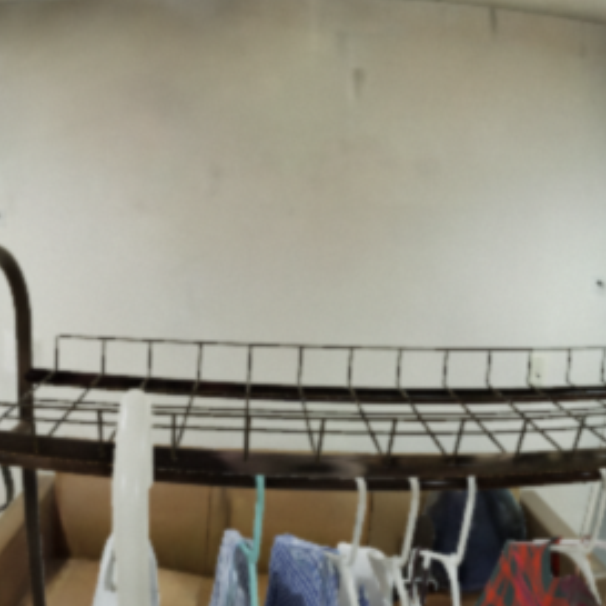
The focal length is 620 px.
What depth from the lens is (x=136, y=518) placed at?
0.363ft

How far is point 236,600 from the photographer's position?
580mm

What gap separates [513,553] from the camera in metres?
0.78

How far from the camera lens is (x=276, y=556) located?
76.1 centimetres

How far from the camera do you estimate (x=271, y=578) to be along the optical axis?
0.78 metres

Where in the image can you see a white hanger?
[127, 458]

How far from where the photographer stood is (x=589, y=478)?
59.9 cm

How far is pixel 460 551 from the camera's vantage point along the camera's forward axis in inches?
22.62
